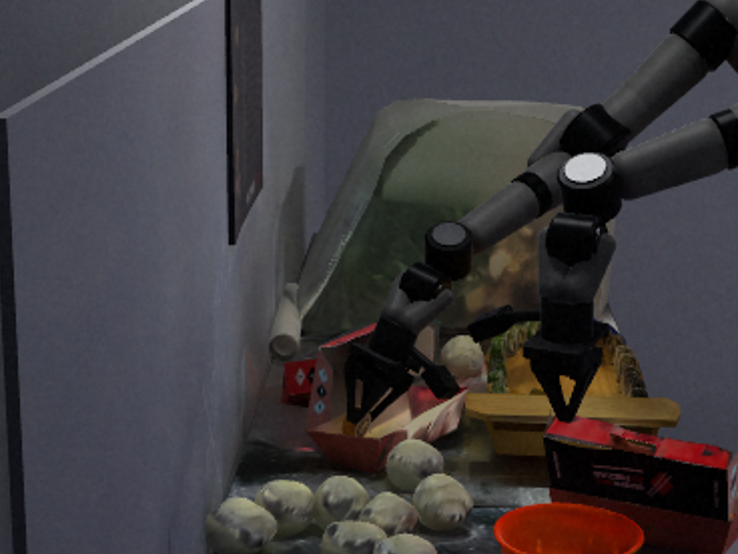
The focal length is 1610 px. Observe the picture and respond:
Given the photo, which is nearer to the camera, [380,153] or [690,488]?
[690,488]

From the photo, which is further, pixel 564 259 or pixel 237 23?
pixel 237 23

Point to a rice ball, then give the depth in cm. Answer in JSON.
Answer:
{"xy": [424, 462], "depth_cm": 201.7}

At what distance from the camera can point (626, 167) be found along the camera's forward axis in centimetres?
171.9

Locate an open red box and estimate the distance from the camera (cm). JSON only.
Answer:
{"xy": [580, 472], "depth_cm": 186.0}

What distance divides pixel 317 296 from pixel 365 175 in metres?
0.212

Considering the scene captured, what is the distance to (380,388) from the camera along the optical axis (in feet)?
6.881

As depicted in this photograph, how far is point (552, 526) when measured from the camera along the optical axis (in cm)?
181.0

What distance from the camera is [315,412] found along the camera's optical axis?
6.890 feet

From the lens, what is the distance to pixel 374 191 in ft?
8.582

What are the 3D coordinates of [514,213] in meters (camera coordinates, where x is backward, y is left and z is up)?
(-2.189, -0.198, 0.086)

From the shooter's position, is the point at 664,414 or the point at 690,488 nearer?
the point at 690,488

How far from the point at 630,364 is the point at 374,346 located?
1.253 feet

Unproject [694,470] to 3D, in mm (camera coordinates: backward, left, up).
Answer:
(-1781, -362, -215)

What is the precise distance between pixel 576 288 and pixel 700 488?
0.291m

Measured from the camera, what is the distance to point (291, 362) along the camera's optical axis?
235.7cm

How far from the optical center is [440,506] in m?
1.895

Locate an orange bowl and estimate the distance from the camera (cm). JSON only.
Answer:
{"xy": [580, 548], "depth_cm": 180.2}

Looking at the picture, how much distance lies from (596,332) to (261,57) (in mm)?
800

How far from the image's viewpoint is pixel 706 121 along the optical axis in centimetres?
173.0
